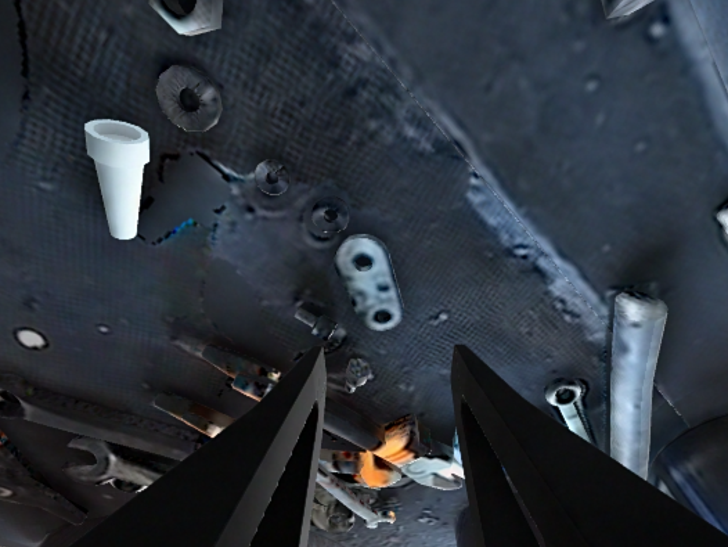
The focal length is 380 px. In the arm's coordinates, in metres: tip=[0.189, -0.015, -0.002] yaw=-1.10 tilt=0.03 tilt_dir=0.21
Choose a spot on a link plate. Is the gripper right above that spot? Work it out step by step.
Link plate: pixel (371, 280)
Going straight down, the gripper lands at: (385, 283)
Offset right in the image: about -0.006 m
Offset up in the image: about 0.002 m
Image right, in the arm's axes = (cos(yaw), sin(yaw)) = (cos(-1.10), sin(-1.10)) = (0.454, -0.891)
Image up, in the arm's axes = (-sin(yaw), cos(yaw)) = (0.891, 0.454)
Move = offset right * image right + offset up * image up = -0.006 * (0.454, -0.891) + 0.002 * (0.891, 0.454) = (-0.001, 0.006) m
Goal = tip + move = (0.189, -0.015) + (-0.001, 0.006) = (0.188, -0.009) m
Distance to move = sqrt((-0.001)^2 + 0.006^2) = 0.006 m
Lined up (within 0.02 m)? 0.006 < 0.02, so yes
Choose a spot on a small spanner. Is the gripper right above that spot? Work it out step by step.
Small spanner: pixel (569, 396)
Going straight down, the gripper lands at: (385, 283)
Offset right in the image: about 0.093 m
Offset up in the image: about -0.067 m
Image right, in the arm's axes = (cos(yaw), sin(yaw)) = (cos(-1.10), sin(-1.10)) = (0.454, -0.891)
Image up, in the arm's axes = (-sin(yaw), cos(yaw)) = (0.891, 0.454)
Move = offset right * image right + offset up * image up = 0.093 * (0.454, -0.891) + (-0.067) * (0.891, 0.454) = (-0.017, -0.113) m
Goal = tip + move = (0.189, -0.015) + (-0.017, -0.113) = (0.172, -0.128) m
Distance to move = sqrt((-0.017)^2 + (-0.113)^2) = 0.114 m
Lined up (within 0.02 m)? 0.114 >= 0.02, so no
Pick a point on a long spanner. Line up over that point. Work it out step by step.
Long spanner: pixel (126, 427)
Going straight down, the gripper lands at: (385, 283)
Offset right in the image: about -0.125 m
Offset up in the image: about -0.076 m
Image right, in the arm's axes = (cos(yaw), sin(yaw)) = (cos(-1.10), sin(-1.10)) = (0.454, -0.891)
Image up, in the arm's axes = (-sin(yaw), cos(yaw)) = (0.891, 0.454)
Move = offset right * image right + offset up * image up = -0.125 * (0.454, -0.891) + (-0.076) * (0.891, 0.454) = (-0.124, 0.077) m
Goal = tip + move = (0.189, -0.015) + (-0.124, 0.077) = (0.065, 0.062) m
Distance to move = sqrt((-0.124)^2 + 0.077^2) = 0.146 m
Already lined up (within 0.02 m)? 0.146 >= 0.02, so no
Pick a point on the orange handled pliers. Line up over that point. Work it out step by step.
Orange handled pliers: pixel (381, 450)
Going straight down, the gripper lands at: (385, 283)
Offset right in the image: about -0.003 m
Offset up in the image: about -0.089 m
Image right, in the arm's axes = (cos(yaw), sin(yaw)) = (cos(-1.10), sin(-1.10)) = (0.454, -0.891)
Image up, in the arm's axes = (-sin(yaw), cos(yaw)) = (0.891, 0.454)
Move = offset right * image right + offset up * image up = -0.003 * (0.454, -0.891) + (-0.089) * (0.891, 0.454) = (-0.081, -0.038) m
Goal = tip + move = (0.189, -0.015) + (-0.081, -0.038) = (0.108, -0.053) m
Distance to move = sqrt((-0.081)^2 + (-0.038)^2) = 0.089 m
Already lined up (within 0.02 m)? 0.089 >= 0.02, so no
